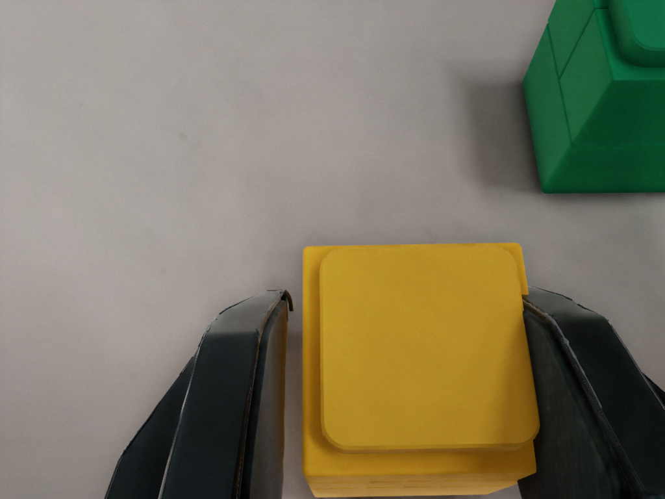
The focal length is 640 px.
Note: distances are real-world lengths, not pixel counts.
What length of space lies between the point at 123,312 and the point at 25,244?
0.027m

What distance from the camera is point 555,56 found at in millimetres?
132

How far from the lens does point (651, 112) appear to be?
4.49 inches

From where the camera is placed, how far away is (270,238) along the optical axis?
0.136 meters

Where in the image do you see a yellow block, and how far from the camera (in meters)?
[415, 379], 0.079 meters

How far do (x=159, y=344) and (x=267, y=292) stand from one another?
0.036 meters

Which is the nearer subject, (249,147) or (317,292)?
(317,292)

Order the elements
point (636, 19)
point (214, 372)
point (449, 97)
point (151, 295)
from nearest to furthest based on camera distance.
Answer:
point (214, 372), point (636, 19), point (151, 295), point (449, 97)

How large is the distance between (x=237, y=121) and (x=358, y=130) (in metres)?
0.028

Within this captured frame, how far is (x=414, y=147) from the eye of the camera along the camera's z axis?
146mm

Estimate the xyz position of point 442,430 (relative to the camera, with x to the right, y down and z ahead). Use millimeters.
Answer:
(13, 22, 77)

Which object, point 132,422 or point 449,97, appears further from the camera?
point 449,97

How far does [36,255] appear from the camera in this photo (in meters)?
0.134

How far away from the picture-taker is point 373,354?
0.265 ft

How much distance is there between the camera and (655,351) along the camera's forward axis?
0.126 m

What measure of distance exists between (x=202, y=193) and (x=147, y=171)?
14 millimetres

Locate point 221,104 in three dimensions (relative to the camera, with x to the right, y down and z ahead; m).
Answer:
(-0.026, -0.034, 0.150)

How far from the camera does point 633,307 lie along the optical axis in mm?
130
